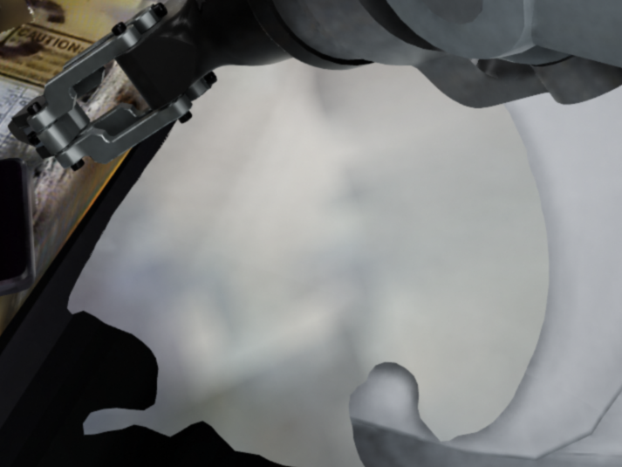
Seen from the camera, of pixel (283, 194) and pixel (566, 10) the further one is pixel (283, 194).
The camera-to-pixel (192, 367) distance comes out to forty-three inches.
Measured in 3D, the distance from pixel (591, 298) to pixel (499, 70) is seventeen inches.
